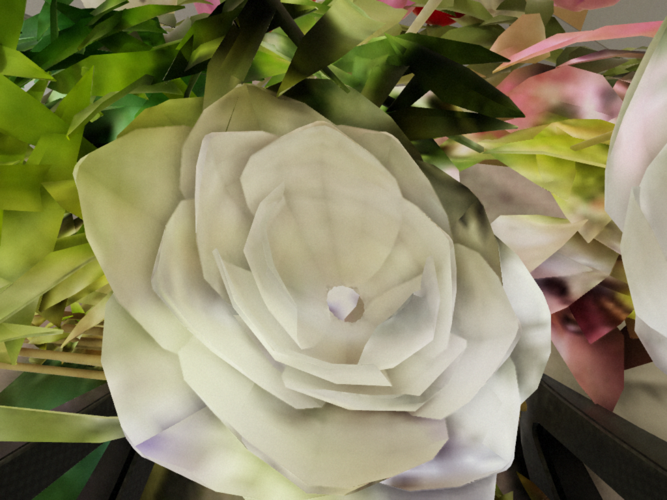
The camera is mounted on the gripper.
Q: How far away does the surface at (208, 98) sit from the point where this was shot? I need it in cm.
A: It's roughly 2.4 cm from the lens.
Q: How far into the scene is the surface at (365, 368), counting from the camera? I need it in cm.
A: It's about 1.7 cm away.
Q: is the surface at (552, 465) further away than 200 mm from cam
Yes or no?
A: no
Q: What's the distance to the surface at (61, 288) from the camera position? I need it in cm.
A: Roughly 6.7 cm from the viewpoint.
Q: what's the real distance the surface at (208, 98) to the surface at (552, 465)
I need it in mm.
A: Straight line: 100 mm.
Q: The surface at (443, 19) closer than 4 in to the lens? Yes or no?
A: no
